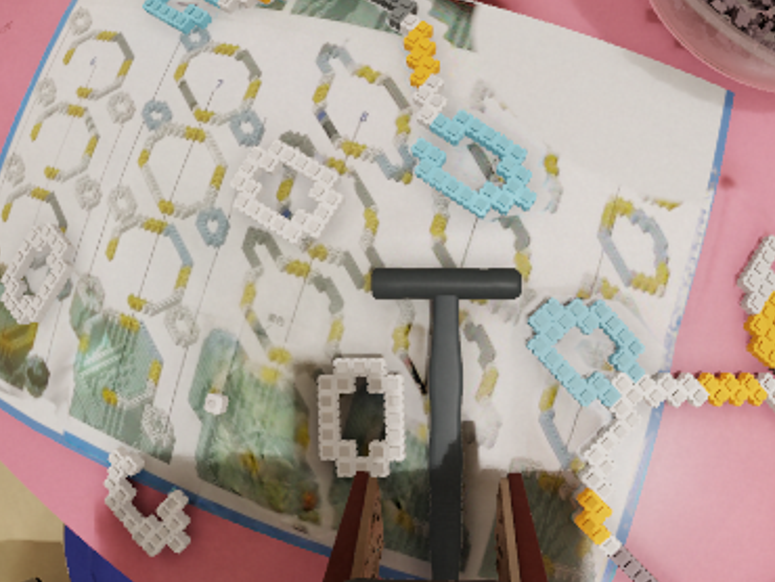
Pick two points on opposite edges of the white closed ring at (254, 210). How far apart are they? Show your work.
True size ≈ 2.9 cm
Edge pixels: (266, 227), (309, 157)
Size in the image = √((309 − 266)² + (227 − 157)²) = 82 px
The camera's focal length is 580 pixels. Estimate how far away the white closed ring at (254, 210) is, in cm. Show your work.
Depth = focal length × true size ÷ size in the image = 580 × 2.9 ÷ 82 = 20.5 cm
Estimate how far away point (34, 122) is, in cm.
20.7
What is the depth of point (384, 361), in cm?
19.0
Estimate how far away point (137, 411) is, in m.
0.196
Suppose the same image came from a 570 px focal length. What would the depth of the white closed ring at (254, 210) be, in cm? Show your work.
Depth = focal length × true size ÷ size in the image = 570 × 2.9 ÷ 82 = 20.2 cm
